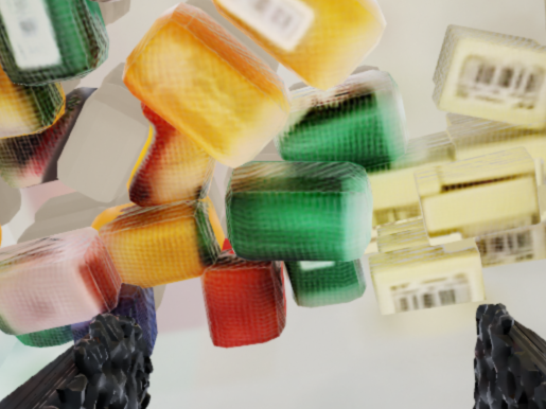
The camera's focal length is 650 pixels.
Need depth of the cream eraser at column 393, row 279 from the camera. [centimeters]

About 18.9 centimeters.

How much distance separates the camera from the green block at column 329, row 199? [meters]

About 0.158 meters.

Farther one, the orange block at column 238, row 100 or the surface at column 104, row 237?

The surface at column 104, row 237.

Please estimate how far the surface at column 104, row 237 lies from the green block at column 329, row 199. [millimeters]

About 69 millimeters.

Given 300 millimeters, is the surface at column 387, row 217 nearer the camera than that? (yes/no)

Yes.

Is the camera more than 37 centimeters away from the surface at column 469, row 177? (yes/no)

No.

